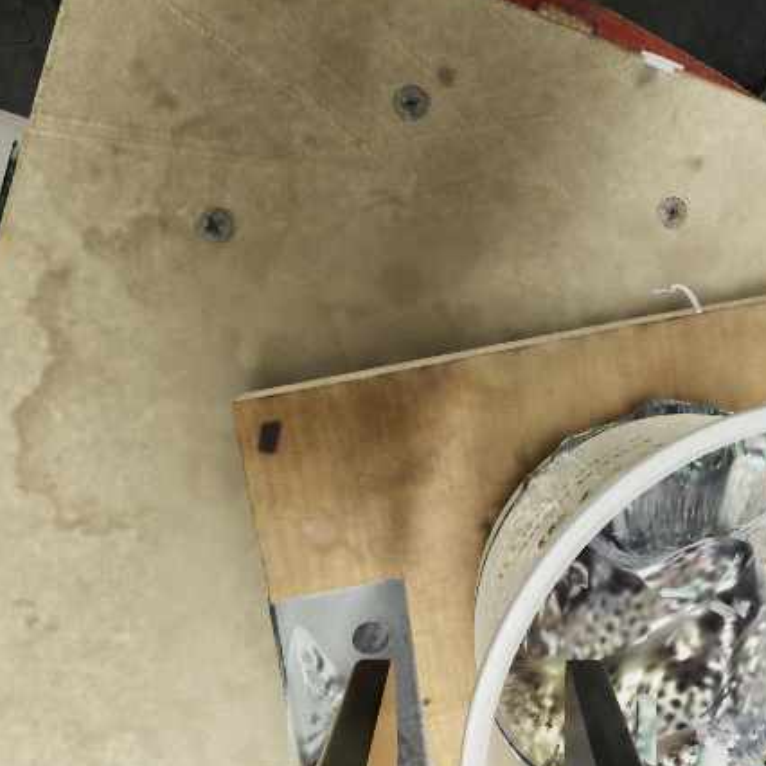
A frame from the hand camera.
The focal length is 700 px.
- Fingers closer to the surface at (x=106, y=267) or the surface at (x=655, y=578)?
- the surface at (x=655, y=578)
